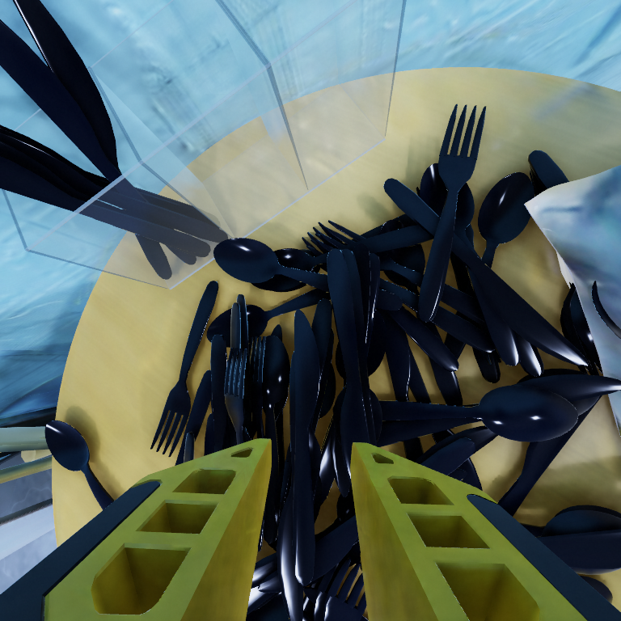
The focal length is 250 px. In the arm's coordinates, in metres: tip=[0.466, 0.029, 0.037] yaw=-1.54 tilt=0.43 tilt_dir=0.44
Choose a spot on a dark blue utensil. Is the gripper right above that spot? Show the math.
Dark blue utensil: pixel (353, 271)
Spot straight below the gripper: (334, 393)
Error right in the image ≈ 0.013 m
Error up in the image ≈ 0.082 m
Image right, in the arm's axes = (cos(yaw), sin(yaw)) = (cos(-1.54), sin(-1.54)) = (0.031, -1.000)
Image up, in the arm's axes = (-sin(yaw), cos(yaw)) = (1.000, 0.031)
Move = error right × image right + error up × image up = 0.013 × (0.031, -1.000) + 0.082 × (1.000, 0.031) = (0.082, -0.010) m
New position = tip + move = (0.466, 0.029) + (0.082, -0.010) = (0.548, 0.019) m
Distance to move = √(0.082² + (-0.010)²) = 0.083 m
Lined up (within 0.02 m)? 0.083 ≥ 0.02, so no
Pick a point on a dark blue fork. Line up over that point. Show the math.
Dark blue fork: pixel (450, 166)
Spot straight below the gripper: (334, 393)
Error right in the image ≈ 0.075 m
Error up in the image ≈ 0.156 m
Image right, in the arm's axes = (cos(yaw), sin(yaw)) = (cos(-1.54), sin(-1.54)) = (0.031, -1.000)
Image up, in the arm's axes = (-sin(yaw), cos(yaw)) = (1.000, 0.031)
Move = error right × image right + error up × image up = 0.075 × (0.031, -1.000) + 0.156 × (1.000, 0.031) = (0.158, -0.070) m
New position = tip + move = (0.466, 0.029) + (0.158, -0.070) = (0.624, -0.041) m
Distance to move = √(0.158² + (-0.070)²) = 0.173 m
Lined up before moving (within 0.02 m)? 0.173 ≥ 0.02, so no
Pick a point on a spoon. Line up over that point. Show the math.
Spoon: pixel (555, 411)
Spot straight below the gripper: (334, 393)
Error right in the image ≈ 0.125 m
Error up in the image ≈ 0.002 m
Image right, in the arm's axes = (cos(yaw), sin(yaw)) = (cos(-1.54), sin(-1.54)) = (0.031, -1.000)
Image up, in the arm's axes = (-sin(yaw), cos(yaw)) = (1.000, 0.031)
Move = error right × image right + error up × image up = 0.125 × (0.031, -1.000) + 0.002 × (1.000, 0.031) = (0.006, -0.125) m
New position = tip + move = (0.466, 0.029) + (0.006, -0.125) = (0.472, -0.096) m
Distance to move = √(0.006² + (-0.125)²) = 0.125 m
Lined up before moving (within 0.02 m)? 0.125 ≥ 0.02, so no
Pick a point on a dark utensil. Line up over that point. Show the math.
Dark utensil: pixel (234, 322)
Spot straight below the gripper: (334, 393)
Error right in the image ≈ -0.076 m
Error up in the image ≈ 0.048 m
Image right, in the arm's axes = (cos(yaw), sin(yaw)) = (cos(-1.54), sin(-1.54)) = (0.031, -1.000)
Image up, in the arm's axes = (-sin(yaw), cos(yaw)) = (1.000, 0.031)
Move = error right × image right + error up × image up = -0.076 × (0.031, -1.000) + 0.048 × (1.000, 0.031) = (0.046, 0.077) m
New position = tip + move = (0.466, 0.029) + (0.046, 0.077) = (0.512, 0.106) m
Distance to move = √(0.046² + 0.077²) = 0.090 m
Lined up before moving (within 0.02 m)? 0.090 ≥ 0.02, so no
